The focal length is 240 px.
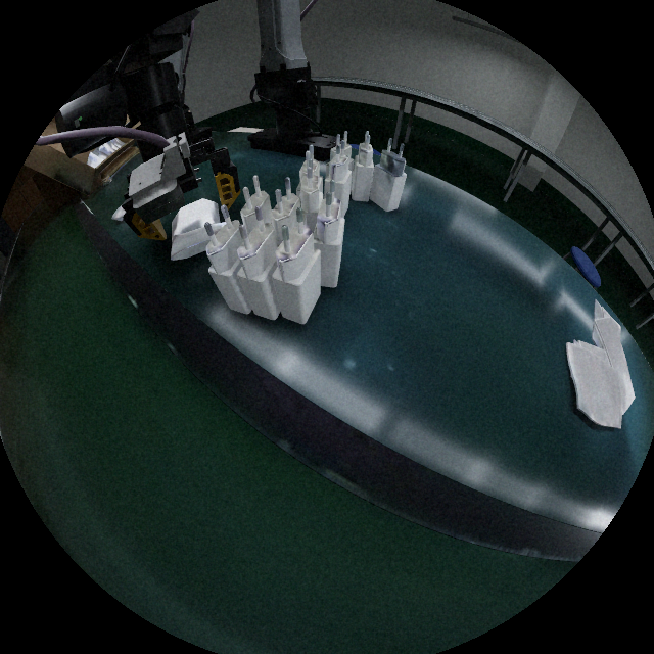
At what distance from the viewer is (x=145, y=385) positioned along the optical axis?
161 millimetres

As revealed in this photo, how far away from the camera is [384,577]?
0.099 meters

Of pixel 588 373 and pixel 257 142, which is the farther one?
pixel 257 142

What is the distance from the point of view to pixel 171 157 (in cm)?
11.5

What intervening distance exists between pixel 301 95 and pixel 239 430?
17.40 inches

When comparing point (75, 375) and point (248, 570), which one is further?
point (75, 375)

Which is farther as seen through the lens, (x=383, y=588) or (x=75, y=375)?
(x=75, y=375)

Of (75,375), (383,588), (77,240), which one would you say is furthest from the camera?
(77,240)

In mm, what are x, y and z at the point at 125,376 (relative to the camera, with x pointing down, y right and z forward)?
(46, -189, 162)

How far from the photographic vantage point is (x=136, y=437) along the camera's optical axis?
139mm

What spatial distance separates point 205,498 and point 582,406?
0.375 metres

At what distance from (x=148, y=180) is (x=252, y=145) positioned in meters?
0.351

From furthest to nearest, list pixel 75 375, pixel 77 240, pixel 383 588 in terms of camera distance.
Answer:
pixel 77 240, pixel 75 375, pixel 383 588

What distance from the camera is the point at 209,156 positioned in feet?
0.565

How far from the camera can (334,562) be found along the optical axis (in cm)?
10.7

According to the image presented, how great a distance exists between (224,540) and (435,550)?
156 mm

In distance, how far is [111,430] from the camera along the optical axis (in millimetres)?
138

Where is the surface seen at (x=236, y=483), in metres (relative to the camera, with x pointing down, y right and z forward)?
(0.110, -0.064, 0.133)

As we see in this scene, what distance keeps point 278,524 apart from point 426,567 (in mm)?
119

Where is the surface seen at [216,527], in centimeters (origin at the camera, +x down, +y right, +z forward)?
(14.5, -8.0, 11.5)

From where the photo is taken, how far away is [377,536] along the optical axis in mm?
117

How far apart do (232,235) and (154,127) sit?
16.1 cm

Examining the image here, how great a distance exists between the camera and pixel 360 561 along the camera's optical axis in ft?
0.353
